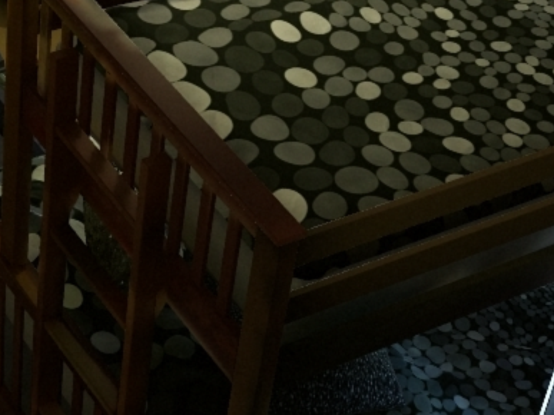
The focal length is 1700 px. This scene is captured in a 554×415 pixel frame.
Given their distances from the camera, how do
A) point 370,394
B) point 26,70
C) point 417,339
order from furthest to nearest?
1. point 417,339
2. point 370,394
3. point 26,70

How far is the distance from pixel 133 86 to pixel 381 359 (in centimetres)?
112.8

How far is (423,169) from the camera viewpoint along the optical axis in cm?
350.2

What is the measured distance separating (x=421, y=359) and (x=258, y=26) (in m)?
1.046

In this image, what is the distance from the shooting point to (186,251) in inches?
179.20

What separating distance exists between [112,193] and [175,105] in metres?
0.261

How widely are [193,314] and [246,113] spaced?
1.463ft

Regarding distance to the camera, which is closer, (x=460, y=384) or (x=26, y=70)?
(x=26, y=70)

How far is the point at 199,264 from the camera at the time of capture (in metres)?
3.354

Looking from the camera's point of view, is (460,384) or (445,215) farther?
(460,384)

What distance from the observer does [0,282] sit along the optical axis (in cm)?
429.3

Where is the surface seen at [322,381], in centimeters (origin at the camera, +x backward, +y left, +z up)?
(-403.8, -10.8, -41.2)

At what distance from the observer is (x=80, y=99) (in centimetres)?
361.3

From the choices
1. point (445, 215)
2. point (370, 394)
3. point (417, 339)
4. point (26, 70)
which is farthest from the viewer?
point (417, 339)

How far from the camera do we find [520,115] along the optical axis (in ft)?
12.096

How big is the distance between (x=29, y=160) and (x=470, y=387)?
1241 mm

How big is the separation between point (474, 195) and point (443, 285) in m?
0.264

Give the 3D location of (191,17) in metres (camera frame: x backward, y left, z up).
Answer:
(-3.795, 0.192, 0.423)

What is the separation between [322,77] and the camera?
3691 mm

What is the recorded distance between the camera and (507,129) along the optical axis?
364.2 centimetres

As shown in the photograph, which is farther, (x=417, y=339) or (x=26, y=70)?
(x=417, y=339)

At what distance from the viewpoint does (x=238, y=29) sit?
378.6 cm

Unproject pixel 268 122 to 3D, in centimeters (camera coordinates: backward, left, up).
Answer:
(-354.9, 1.8, 17.7)
